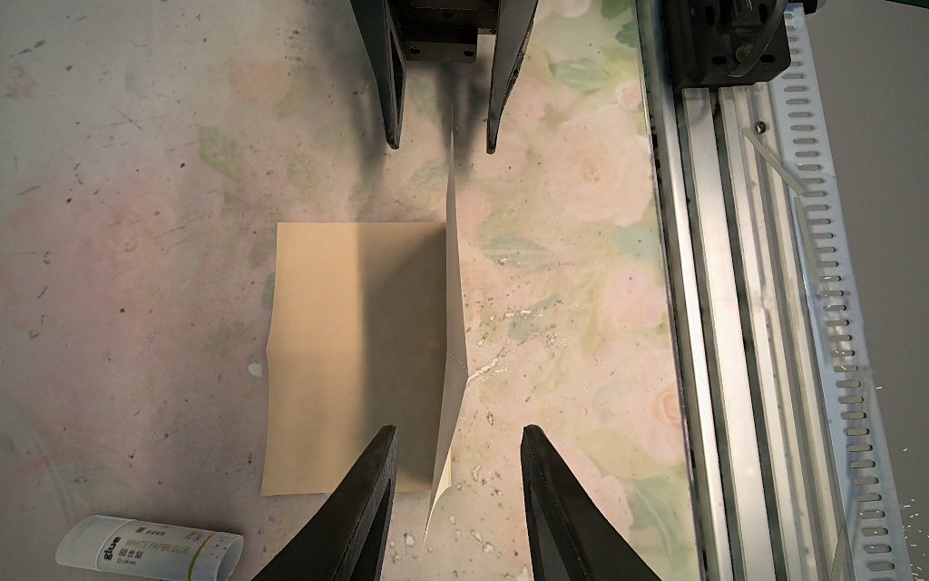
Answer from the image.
[request] Does the spot at pixel (147, 39) lie closer than 80 cm to the tips of the claw?
A) Yes
B) No
[reply] A) Yes
[request] How far ahead along the tool axis is the brown folded paper at (339, 383) from the TCP?
A) 5 cm
B) 10 cm
C) 2 cm
[reply] B) 10 cm
[request] 10 cm forward along the gripper axis — would that still leave it short of the spot at pixel (711, 487)?
A) No
B) Yes
[reply] A) No
[request] left/right distance from the fingertips to the white glue stick at (190, 564)
A) 16 cm left
B) 16 cm right
[reply] A) 16 cm left
[request] What's the distance from the claw tips to the spot at pixel (610, 328)?
A) 32 cm
B) 113 cm
C) 17 cm
D) 60 cm
[reply] C) 17 cm
[request] sideways and vertical correction to aim the gripper at the spot at pixel (711, 487)?
A) 18 cm right, 14 cm up
B) 18 cm left, 14 cm up
C) 18 cm right, 14 cm down
D) 18 cm left, 14 cm down
[reply] C) 18 cm right, 14 cm down
[request] Where along the depth axis is the white glue stick at (190, 564), counting from the camera?
A) 30 cm
B) 19 cm
[reply] B) 19 cm
[request] Camera frame question: should the TCP go up or down to point at the white glue stick at (190, 564)?
A) down
B) up
[reply] A) down
